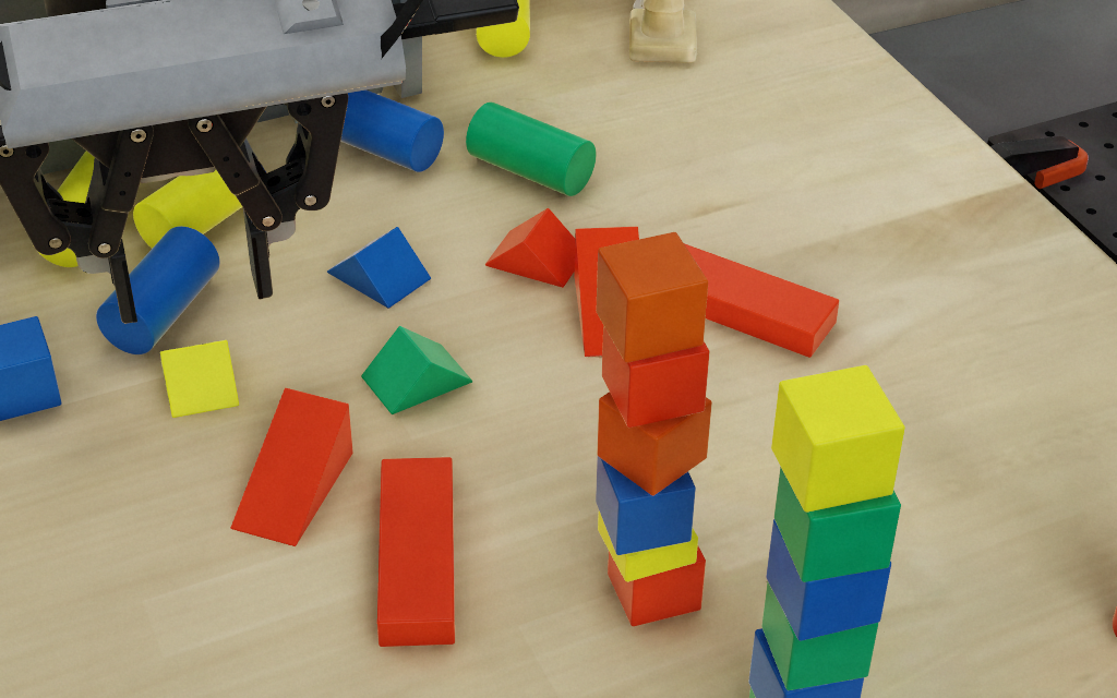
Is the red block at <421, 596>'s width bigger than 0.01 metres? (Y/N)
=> Y.
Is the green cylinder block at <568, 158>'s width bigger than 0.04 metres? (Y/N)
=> N.
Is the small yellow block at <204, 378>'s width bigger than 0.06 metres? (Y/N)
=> N.
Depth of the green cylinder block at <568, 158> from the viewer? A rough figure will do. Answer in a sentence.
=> The distance from the camera to the green cylinder block at <568, 158> is 0.90 metres.
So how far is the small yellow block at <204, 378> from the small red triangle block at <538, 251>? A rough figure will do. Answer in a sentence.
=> The straight-line distance between the small yellow block at <204, 378> and the small red triangle block at <538, 251> is 0.17 metres.
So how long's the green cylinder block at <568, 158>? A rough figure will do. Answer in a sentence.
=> The real-world length of the green cylinder block at <568, 158> comes to approximately 0.07 metres.
